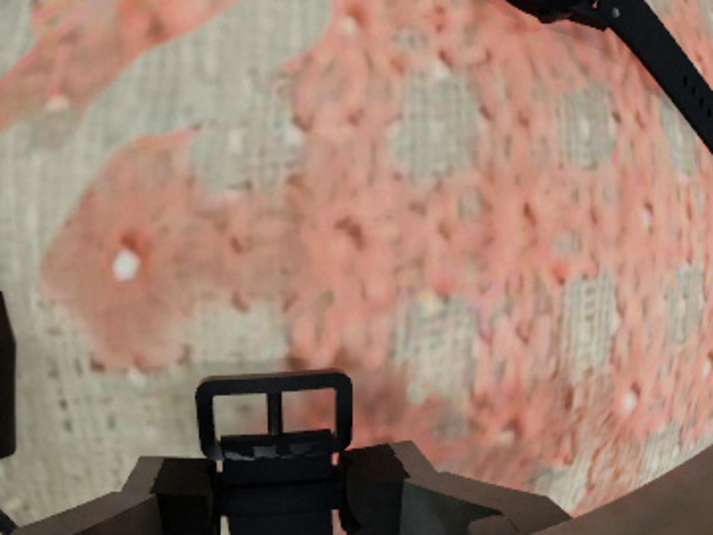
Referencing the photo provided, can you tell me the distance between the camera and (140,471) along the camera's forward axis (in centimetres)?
6.9

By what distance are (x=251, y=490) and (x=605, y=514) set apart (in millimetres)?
61

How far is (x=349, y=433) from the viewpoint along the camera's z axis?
82mm

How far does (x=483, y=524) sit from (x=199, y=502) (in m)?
0.043

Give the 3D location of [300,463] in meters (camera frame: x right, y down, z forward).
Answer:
(-0.009, 0.037, 0.081)

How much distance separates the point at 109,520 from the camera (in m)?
0.052

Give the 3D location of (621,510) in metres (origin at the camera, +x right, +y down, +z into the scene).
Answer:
(0.031, 0.028, 0.041)

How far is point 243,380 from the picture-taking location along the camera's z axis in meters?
0.076

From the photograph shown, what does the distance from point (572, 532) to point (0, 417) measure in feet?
0.338

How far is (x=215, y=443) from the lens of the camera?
76mm

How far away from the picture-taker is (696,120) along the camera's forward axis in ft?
0.383

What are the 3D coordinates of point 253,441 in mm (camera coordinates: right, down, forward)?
(-17, 33, 78)

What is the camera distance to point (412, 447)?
8.3 centimetres

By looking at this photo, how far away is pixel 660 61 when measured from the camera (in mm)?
109

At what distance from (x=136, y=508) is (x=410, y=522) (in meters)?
0.044

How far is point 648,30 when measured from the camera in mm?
106

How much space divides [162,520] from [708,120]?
0.606 ft

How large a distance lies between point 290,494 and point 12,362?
64 millimetres

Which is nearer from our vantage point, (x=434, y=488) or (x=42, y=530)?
(x=42, y=530)
